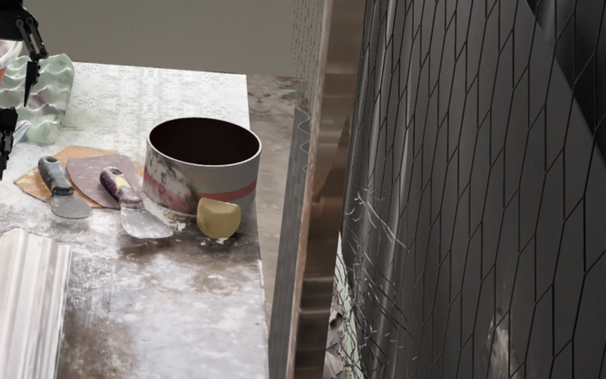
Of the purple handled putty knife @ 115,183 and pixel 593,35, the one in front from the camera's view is pixel 593,35.
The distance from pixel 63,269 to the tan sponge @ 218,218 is 26 centimetres.
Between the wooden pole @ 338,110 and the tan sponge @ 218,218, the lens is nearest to the wooden pole.
